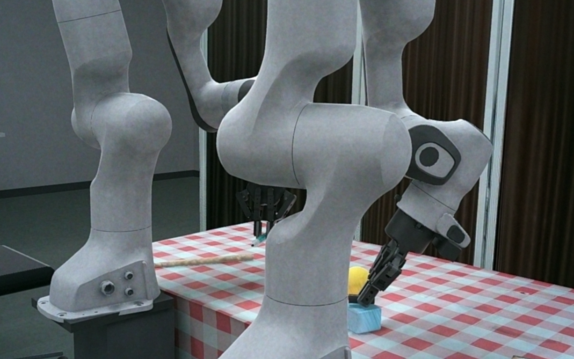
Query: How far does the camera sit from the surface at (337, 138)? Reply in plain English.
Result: About 0.74 m from the camera.
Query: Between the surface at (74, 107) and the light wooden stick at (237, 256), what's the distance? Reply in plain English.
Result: I'd say 0.54 m.
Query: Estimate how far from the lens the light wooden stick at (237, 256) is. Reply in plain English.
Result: It's about 1.51 m away.
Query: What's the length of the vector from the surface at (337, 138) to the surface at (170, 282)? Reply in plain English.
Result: I'd say 0.72 m.
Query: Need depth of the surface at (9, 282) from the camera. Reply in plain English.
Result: I'd say 2.15 m.
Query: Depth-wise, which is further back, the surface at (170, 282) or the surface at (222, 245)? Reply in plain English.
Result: The farther one is the surface at (222, 245).
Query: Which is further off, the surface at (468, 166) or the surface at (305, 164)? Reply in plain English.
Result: The surface at (468, 166) lies farther out.
